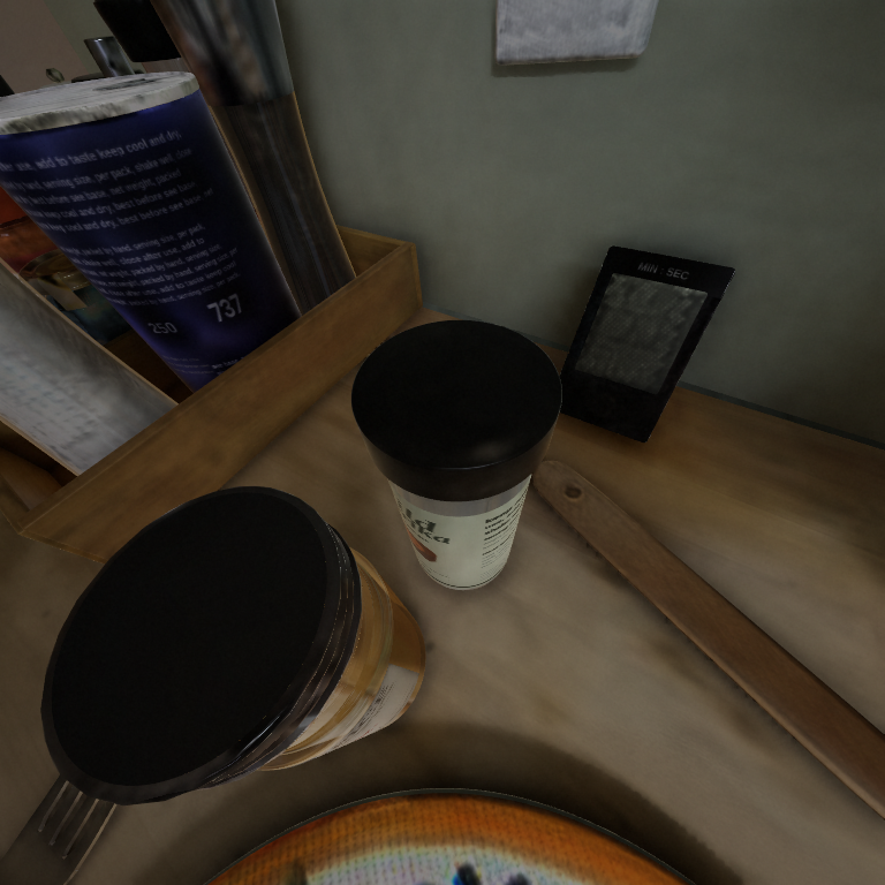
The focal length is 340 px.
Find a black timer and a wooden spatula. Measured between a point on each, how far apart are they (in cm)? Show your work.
Black timer: at (622, 312), depth ≈ 17.7 cm
Wooden spatula: at (832, 717), depth ≈ 11.6 cm
Offset in the image plane ≈ 16.6 cm
Depth offset = 17.7 − 11.6 = 6.1 cm
Straight-line distance = √(offset in the image plane² + depth offset²) = √(16.6² + 6.1²) = 17.7 cm
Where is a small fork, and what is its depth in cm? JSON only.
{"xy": [28, 863], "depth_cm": 11.3}
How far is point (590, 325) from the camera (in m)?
0.18
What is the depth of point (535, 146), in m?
0.18
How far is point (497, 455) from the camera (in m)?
0.07
